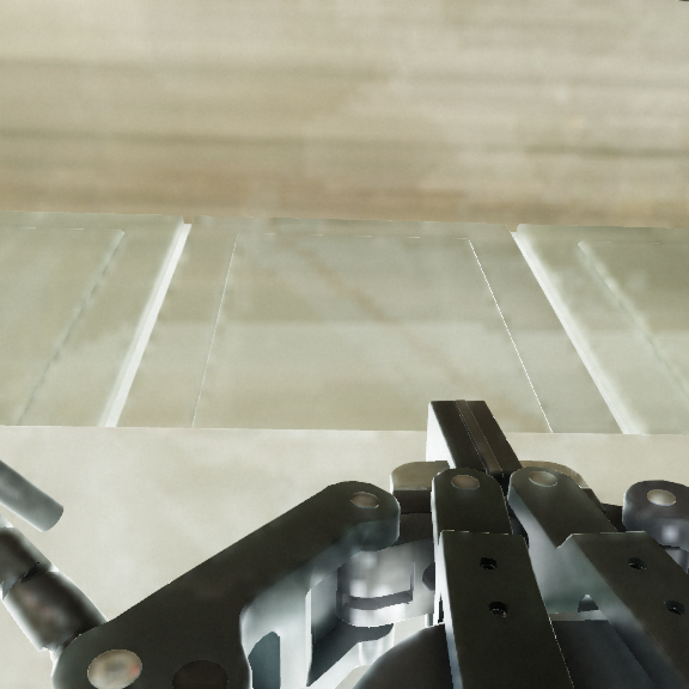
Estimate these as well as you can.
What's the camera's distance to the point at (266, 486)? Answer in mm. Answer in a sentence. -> It's about 201 mm away.
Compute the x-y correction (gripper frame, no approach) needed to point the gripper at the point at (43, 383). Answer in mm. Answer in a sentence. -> Move 234 mm left and 117 mm down.
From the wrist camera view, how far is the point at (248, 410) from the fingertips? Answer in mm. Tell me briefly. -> roughly 355 mm
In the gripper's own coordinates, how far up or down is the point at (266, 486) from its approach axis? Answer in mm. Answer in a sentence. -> Move the gripper 26 mm down.
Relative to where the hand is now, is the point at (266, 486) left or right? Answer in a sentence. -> The answer is left.
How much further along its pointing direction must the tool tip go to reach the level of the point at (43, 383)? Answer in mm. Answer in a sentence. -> The point at (43, 383) is 358 mm ahead.
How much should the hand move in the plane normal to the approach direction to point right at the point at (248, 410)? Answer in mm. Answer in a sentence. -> It's 79 mm left and 127 mm down in the gripper's frame.
